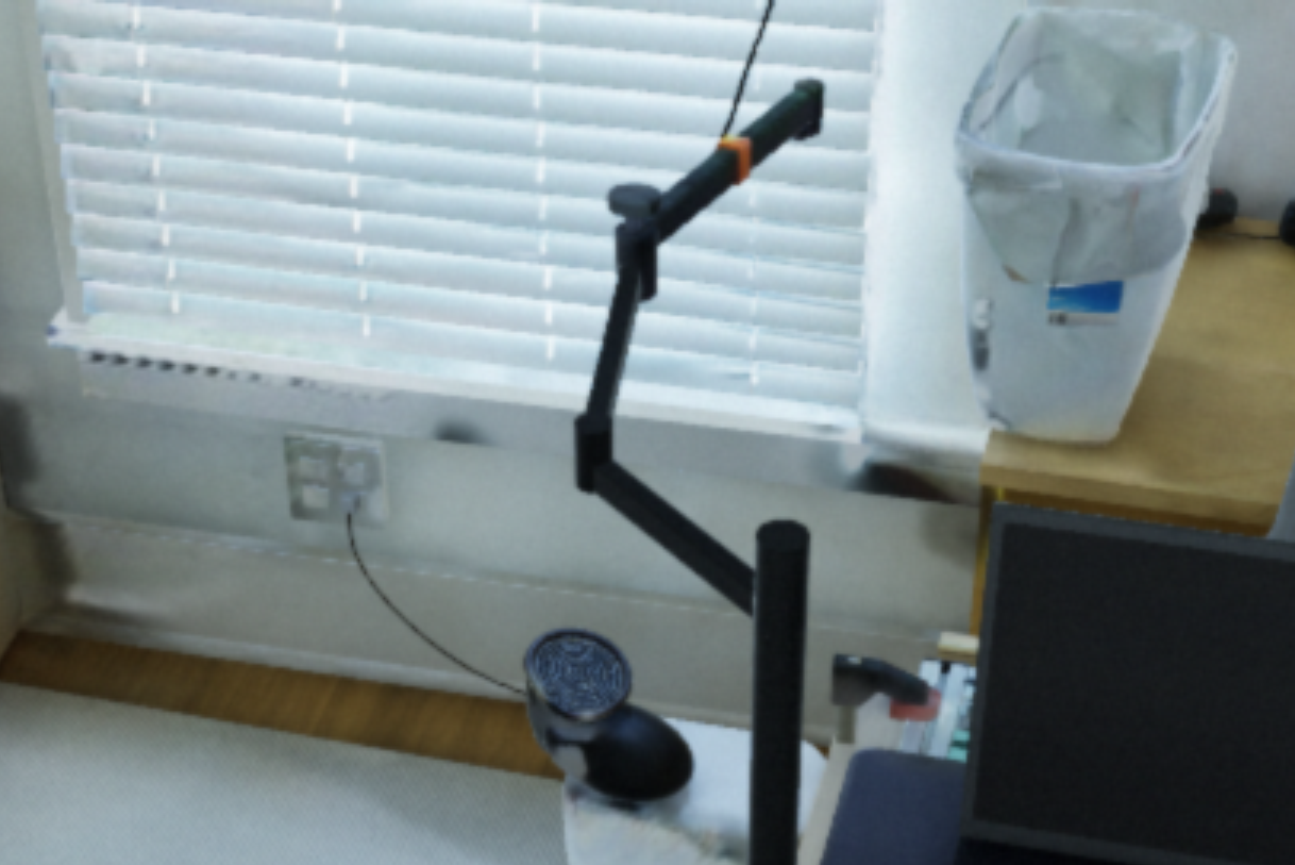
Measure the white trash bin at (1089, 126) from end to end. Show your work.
Actual span ~ 37.2 cm
Edge pixels: (1005, 430), (1118, 13)
Span in pixels = sqrt((1118 - 1005)**2 + (430 - 13)**2) = 432 px
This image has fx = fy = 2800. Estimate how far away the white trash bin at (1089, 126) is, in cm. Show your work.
Distance from the camera = focal length * actual span / span in pixels = 2800 * 37.2 / 432 = 241.1 cm
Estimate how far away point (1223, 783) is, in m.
1.713
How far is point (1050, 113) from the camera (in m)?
2.470
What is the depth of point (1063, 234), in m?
2.226
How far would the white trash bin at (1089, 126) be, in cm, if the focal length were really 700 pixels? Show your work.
Distance from the camera = focal length * actual span / span in pixels = 700 * 37.2 / 432 = 60.3 cm
